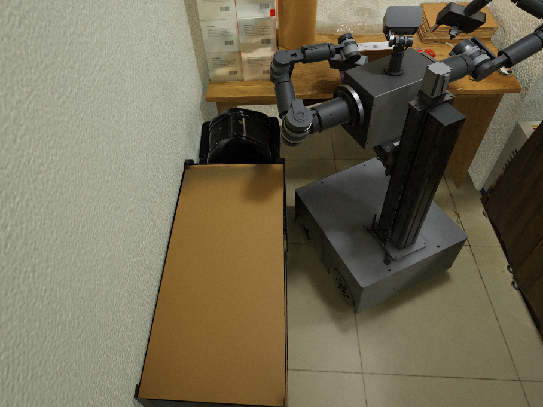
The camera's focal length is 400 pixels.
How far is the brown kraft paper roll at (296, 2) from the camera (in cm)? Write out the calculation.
Physical size ≈ 19.4 cm
Edges: (277, 2), (317, 2)
Size in pixels = 317 − 277 = 40 px
Depth = focal length × physical size / size in pixels = 400 × 19.4 / 40 = 194.0 cm
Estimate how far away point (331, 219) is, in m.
1.87
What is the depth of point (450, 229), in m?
1.77
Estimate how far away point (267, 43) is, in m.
1.79
